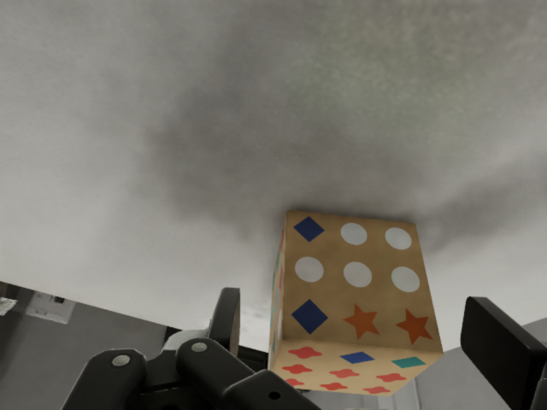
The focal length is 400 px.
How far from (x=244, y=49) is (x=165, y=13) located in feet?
0.078

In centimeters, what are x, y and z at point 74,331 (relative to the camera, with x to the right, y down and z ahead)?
(-49.5, 31.6, 99.9)

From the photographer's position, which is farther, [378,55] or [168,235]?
[168,235]

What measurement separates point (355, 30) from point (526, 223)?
122 millimetres

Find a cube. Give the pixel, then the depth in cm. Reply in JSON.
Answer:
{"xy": [332, 322], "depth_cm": 14.3}

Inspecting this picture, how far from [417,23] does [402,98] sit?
0.025m

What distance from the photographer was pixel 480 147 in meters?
0.143

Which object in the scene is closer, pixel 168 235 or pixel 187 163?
pixel 187 163

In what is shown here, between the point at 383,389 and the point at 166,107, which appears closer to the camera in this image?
the point at 166,107

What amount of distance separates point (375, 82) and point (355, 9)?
0.024 metres

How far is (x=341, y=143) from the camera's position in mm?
145

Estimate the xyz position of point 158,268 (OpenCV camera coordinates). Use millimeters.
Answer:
(-63, 35, 220)

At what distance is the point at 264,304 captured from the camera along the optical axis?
24.8 centimetres

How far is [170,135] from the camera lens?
0.145 metres

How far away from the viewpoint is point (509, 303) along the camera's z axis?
233 mm

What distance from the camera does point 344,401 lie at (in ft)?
3.602

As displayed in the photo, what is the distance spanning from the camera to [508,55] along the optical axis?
4.58 inches

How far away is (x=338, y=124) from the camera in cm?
13.8
